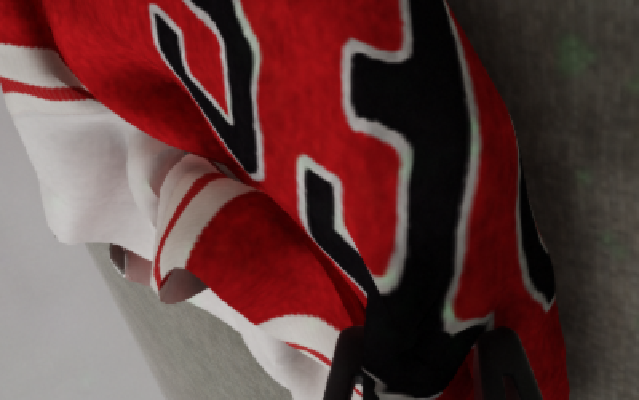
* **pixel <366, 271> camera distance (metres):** 0.111
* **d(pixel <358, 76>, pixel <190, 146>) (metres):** 0.058
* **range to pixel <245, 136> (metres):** 0.120
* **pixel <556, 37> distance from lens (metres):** 0.117
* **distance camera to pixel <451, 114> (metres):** 0.102
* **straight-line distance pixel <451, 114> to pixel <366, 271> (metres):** 0.027
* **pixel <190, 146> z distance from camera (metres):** 0.154
